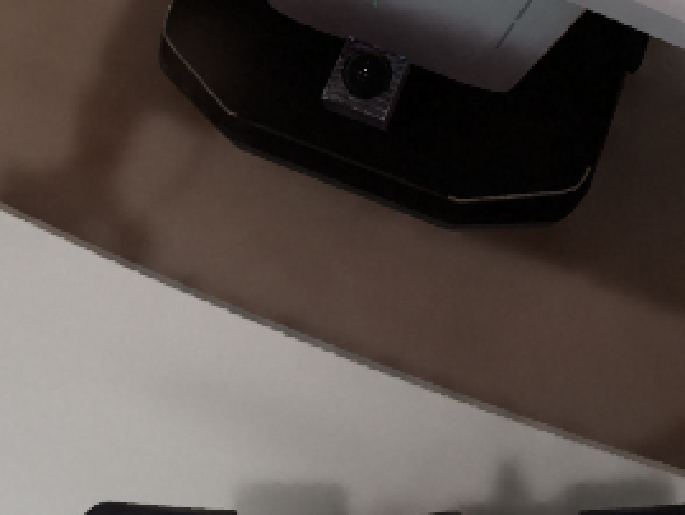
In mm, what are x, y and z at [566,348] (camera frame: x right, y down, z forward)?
(272, 113, 914)

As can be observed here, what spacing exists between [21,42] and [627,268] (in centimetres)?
87.3

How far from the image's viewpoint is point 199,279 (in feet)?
3.138

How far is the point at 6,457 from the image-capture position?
0.651 feet

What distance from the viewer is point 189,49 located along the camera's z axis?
0.838 meters

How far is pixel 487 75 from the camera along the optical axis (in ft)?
2.489

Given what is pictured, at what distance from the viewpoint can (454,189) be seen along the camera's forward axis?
80.2cm

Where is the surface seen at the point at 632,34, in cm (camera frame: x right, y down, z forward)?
(31.1, -23.9, 76.7)

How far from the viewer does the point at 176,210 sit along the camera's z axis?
96.5 cm

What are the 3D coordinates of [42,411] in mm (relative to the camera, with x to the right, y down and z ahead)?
(-82, 42, 198)

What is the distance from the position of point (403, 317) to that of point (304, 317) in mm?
121

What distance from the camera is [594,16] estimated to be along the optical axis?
0.803m

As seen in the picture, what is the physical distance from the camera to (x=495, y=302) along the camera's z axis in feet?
3.034

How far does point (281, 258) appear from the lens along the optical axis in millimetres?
950

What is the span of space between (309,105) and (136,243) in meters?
0.307
